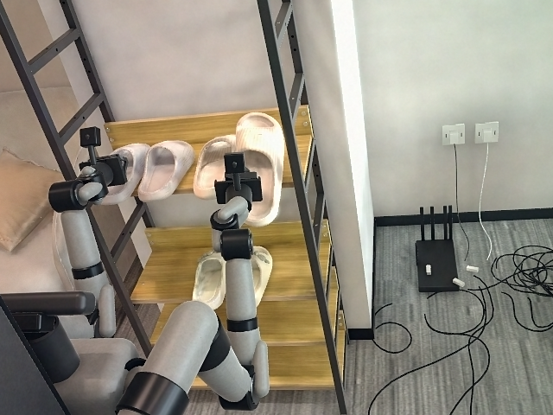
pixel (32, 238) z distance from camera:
2.25 m
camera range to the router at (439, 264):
2.31 m
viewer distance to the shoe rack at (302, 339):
1.76 m
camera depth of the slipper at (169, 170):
1.53 m
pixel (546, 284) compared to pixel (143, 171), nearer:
pixel (143, 171)
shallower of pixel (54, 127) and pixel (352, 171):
pixel (54, 127)
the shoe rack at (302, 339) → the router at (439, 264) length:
0.79 m
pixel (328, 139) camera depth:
1.67 m
